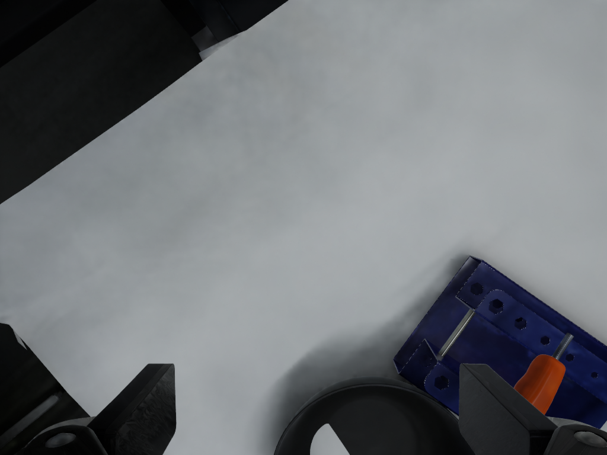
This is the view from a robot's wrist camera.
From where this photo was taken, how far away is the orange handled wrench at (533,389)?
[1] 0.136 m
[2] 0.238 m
2
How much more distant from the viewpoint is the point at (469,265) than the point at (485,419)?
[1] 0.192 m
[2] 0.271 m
2
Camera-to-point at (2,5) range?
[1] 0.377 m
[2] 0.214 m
1
